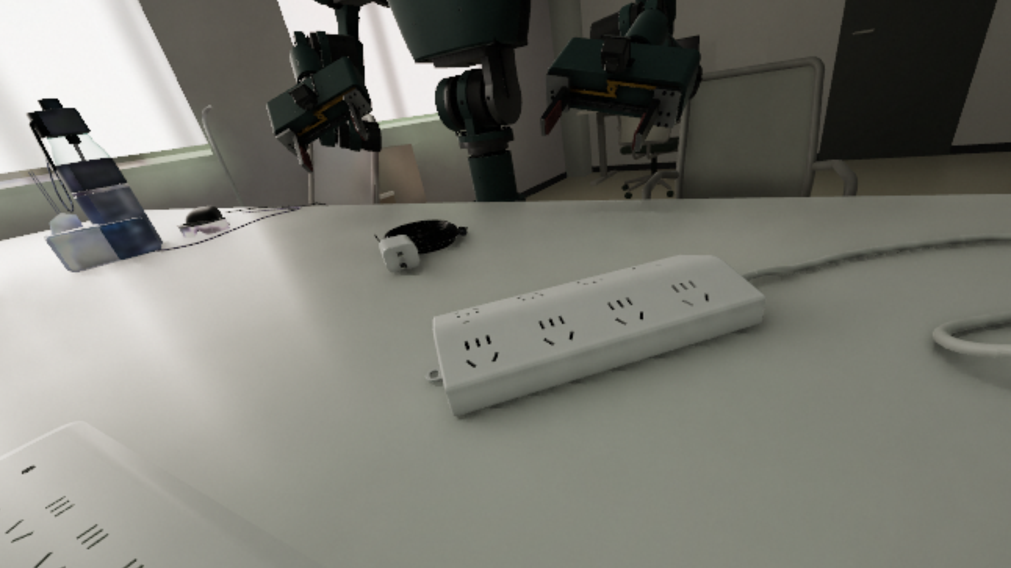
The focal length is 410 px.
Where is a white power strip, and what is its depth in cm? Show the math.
Position in the image: (622, 319)
Edge pixels: (429, 371), (741, 276)
Span in pixels = √((741 − 429)² + (371 − 276)²) = 326 px
True span ≈ 21.3 cm
Depth = focal length × true span ÷ span in pixels = 410 × 21.3 ÷ 326 = 26.8 cm
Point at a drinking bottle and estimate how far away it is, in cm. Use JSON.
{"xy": [85, 177], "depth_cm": 67.8}
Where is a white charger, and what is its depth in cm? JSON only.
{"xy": [417, 240], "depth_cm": 49.7}
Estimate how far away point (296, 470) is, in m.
0.207
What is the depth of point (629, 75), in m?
0.423
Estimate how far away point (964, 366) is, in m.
0.207
